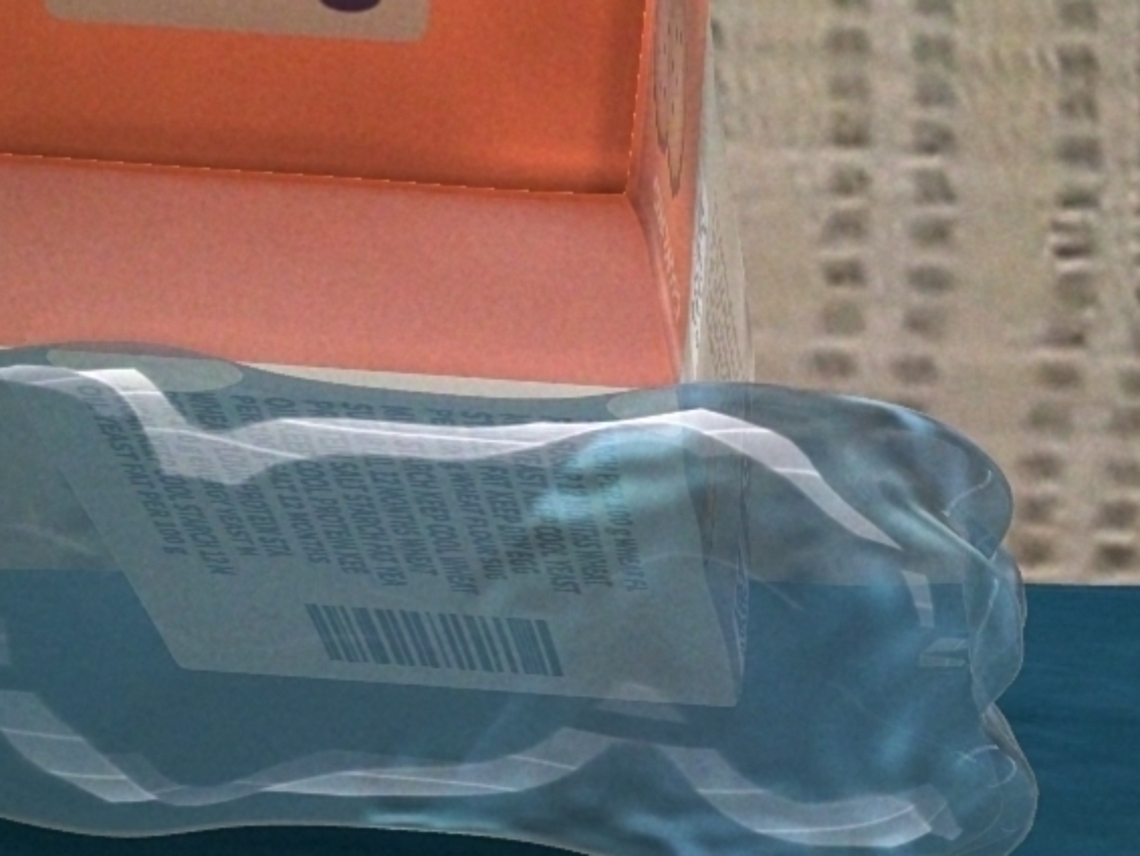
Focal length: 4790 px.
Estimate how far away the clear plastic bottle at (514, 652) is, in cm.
57.6
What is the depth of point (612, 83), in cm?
53.0
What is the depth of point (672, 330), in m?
0.573
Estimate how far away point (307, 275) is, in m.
0.559
